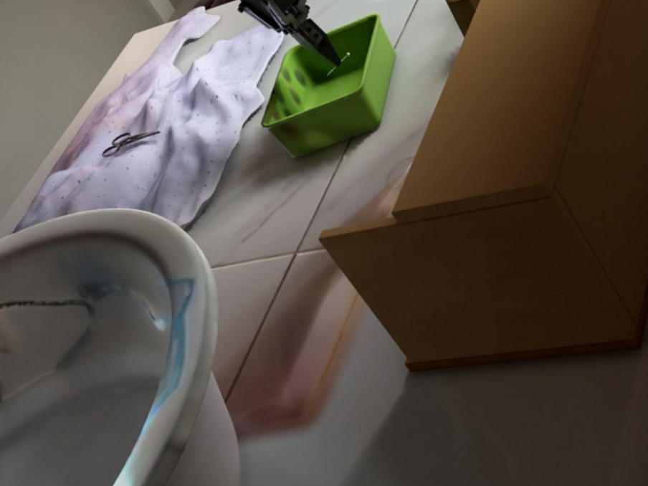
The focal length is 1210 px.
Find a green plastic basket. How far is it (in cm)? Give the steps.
Location: (302, 125)
Edge pixels: (262, 116), (394, 62)
Size in pixels = √((394 - 262)² + (116 - 62)²) = 143 px
Real size ≈ 15.7 cm
Distance from the camera = focal length · real size / size in pixels = 1210 · 15.7 / 143 = 132.8 cm
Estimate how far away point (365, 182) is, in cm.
117.9
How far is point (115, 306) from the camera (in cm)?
106.7
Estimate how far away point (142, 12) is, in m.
3.152
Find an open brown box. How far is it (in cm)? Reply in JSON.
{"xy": [479, 264], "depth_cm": 82.3}
